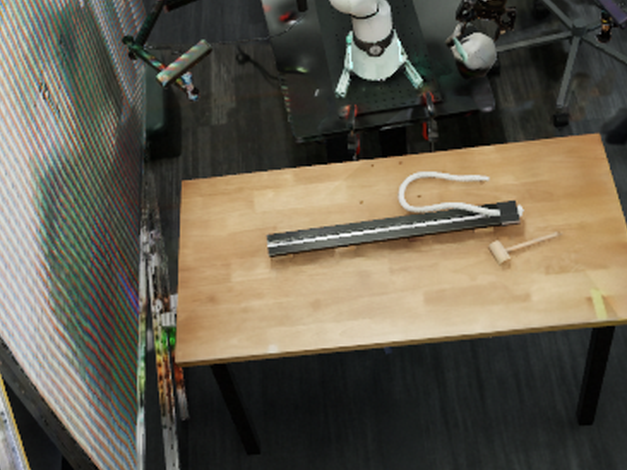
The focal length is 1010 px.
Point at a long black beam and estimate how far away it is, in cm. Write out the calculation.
Location: (382, 228)
Opposite edges: (267, 248), (522, 213)
Span in pixels = √((522 - 267)² + (248 - 213)²) = 257 px
True span ≈ 68.0 cm
Depth = focal length · true span / span in pixels = 1010 · 68.0 / 257 = 267.2 cm
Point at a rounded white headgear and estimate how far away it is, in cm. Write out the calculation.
Location: (478, 57)
Opposite edges: (454, 58), (492, 39)
Span in pixels = √((492 - 454)² + (58 - 39)²) = 42 px
True span ≈ 11.9 cm
Depth = focal length · true span / span in pixels = 1010 · 11.9 / 42 = 286.2 cm
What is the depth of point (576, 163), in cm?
280.4
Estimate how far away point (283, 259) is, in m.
2.756
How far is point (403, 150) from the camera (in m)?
3.124
